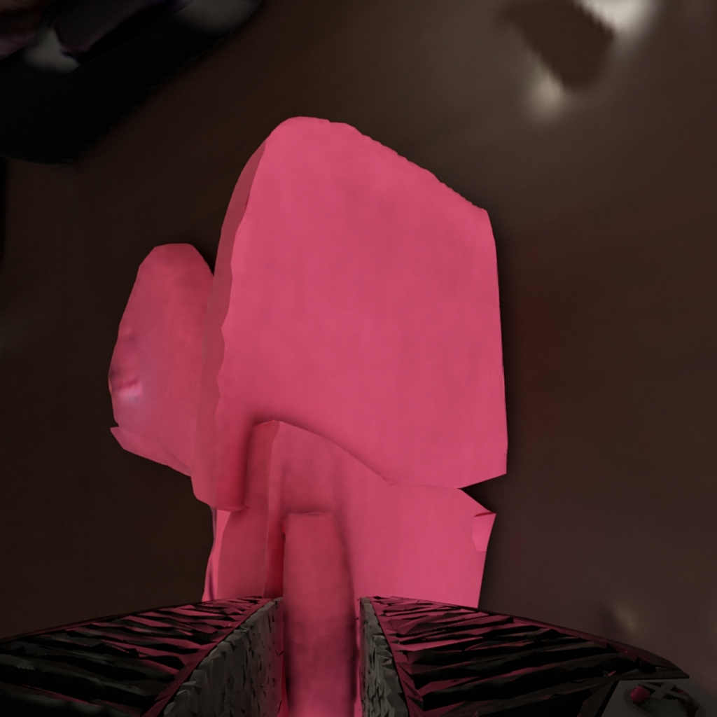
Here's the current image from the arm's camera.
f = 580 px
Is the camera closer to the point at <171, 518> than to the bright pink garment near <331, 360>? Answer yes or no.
No.
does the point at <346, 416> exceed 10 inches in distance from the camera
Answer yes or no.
No.
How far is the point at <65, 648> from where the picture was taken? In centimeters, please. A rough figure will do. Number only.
6
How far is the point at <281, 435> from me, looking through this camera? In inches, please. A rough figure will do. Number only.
4
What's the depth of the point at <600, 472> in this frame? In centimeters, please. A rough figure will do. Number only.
16
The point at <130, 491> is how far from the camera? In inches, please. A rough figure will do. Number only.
12
